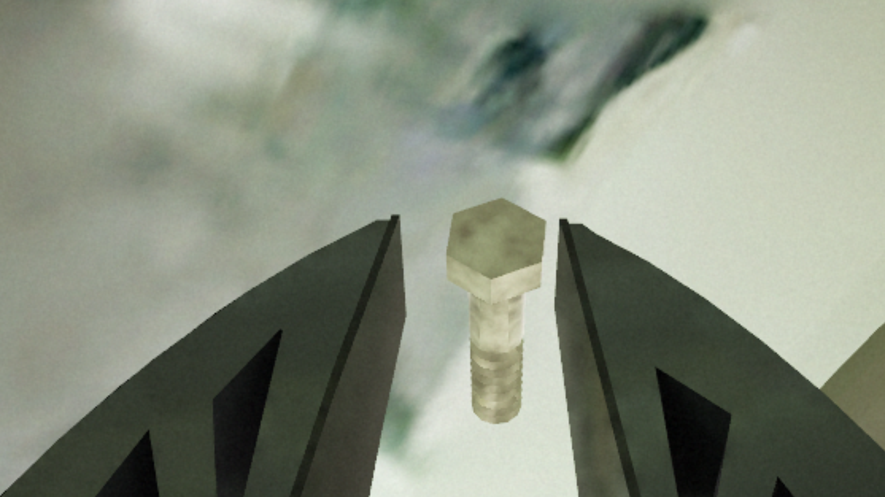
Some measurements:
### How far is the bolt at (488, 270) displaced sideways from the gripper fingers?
0.001 m to the right or so.

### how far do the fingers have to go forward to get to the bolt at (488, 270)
Looks like 0.006 m.

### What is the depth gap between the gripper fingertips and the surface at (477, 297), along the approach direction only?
Around 0.009 m to go.

